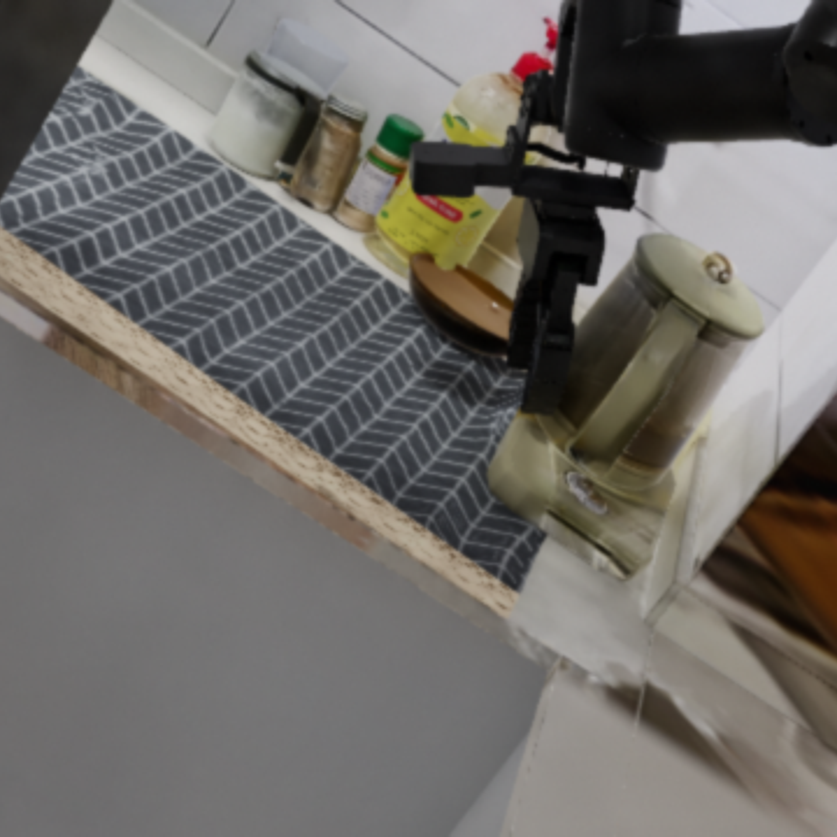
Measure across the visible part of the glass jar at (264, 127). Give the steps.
Actual span ≈ 8.7 cm
Edge pixels: (244, 168), (286, 83)
Apparent span = √((286 − 244)² + (168 − 83)²) = 95 px
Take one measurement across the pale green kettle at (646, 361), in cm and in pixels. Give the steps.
Actual span ≈ 21.2 cm
Edge pixels: (576, 464), (722, 253)
Apparent span = √((722 − 576)² + (464 − 253)²) = 257 px
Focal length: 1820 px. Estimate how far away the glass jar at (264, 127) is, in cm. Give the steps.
Depth = focal length × actual span / apparent span = 1820 × 8.7 / 95 = 166.7 cm
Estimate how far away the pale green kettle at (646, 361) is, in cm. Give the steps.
Depth = focal length × actual span / apparent span = 1820 × 21.2 / 257 = 150.1 cm
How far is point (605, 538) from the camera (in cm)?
141.7
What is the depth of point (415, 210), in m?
1.657
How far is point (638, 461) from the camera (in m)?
1.482
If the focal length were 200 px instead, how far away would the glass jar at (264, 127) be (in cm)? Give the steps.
Depth = focal length × actual span / apparent span = 200 × 8.7 / 95 = 18.3 cm
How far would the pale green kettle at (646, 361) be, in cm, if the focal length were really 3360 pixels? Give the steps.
Depth = focal length × actual span / apparent span = 3360 × 21.2 / 257 = 277.2 cm
